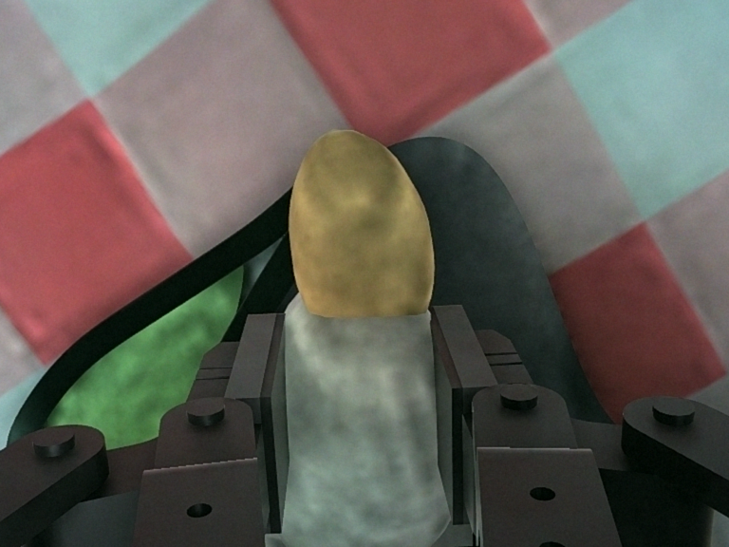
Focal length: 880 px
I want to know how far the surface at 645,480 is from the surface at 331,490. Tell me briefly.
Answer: The distance is about 56mm.
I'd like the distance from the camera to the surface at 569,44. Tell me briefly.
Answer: Approximately 173mm.
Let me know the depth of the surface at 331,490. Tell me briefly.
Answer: Maybe 146mm.
